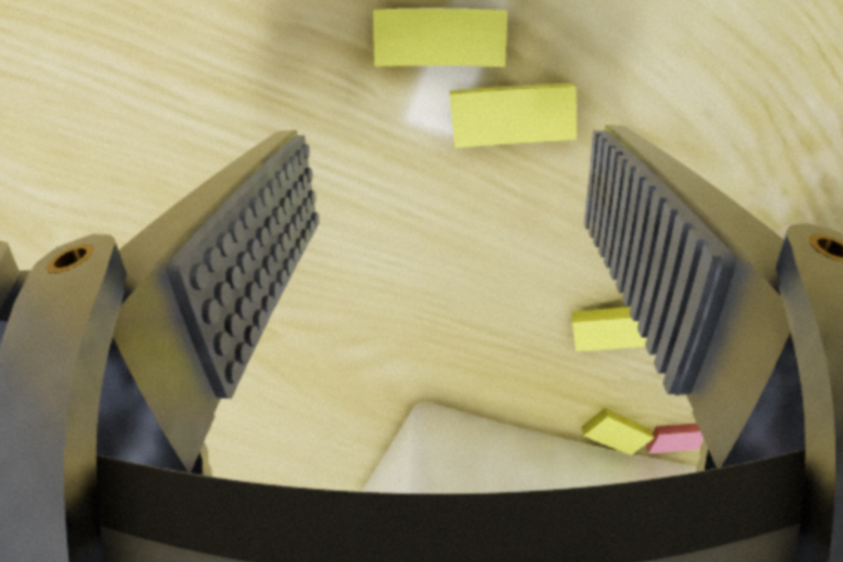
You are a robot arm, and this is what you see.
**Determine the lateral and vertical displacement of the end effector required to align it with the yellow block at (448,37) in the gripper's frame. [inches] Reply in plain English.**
The move is 0.0 inches left and 1.0 inches up.

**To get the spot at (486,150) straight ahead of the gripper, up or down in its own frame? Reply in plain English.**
In the tool frame, the vertical direction toward the spot at (486,150) is down.

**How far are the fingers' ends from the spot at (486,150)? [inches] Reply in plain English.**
That's about 3.2 inches.

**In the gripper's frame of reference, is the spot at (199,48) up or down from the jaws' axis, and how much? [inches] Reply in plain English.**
Looks like 1.1 inches up.

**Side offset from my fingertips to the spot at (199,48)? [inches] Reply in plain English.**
Close to 3.8 inches left.

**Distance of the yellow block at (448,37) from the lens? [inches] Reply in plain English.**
It's roughly 5.9 inches from the lens.

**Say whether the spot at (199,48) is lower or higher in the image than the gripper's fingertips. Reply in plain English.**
In the image, the spot at (199,48) appears higher than the gripper's fingertips.

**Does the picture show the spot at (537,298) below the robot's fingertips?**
Yes.

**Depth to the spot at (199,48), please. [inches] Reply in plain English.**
Maybe 6.0 inches.

